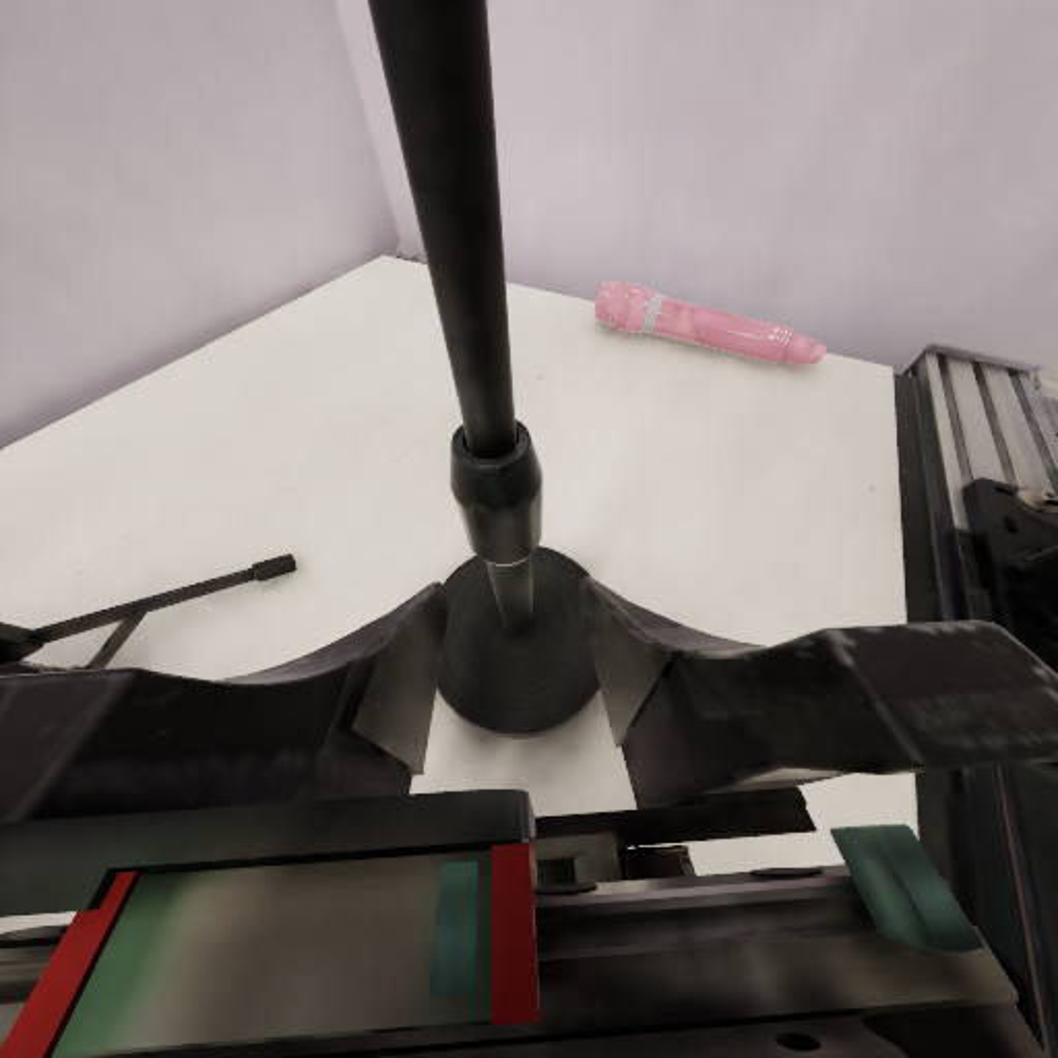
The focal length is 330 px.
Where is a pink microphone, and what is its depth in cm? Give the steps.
Position in the image: (711, 323)
Edge pixels: (597, 299), (826, 349)
Span in pixels = √((826 - 597)² + (349 - 299)²) = 234 px
True span ≈ 23.3 cm
Depth = focal length · true span / span in pixels = 330 · 23.3 / 234 = 32.9 cm
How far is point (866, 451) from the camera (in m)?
0.282
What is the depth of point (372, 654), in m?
0.079
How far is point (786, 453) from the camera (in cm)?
28.2
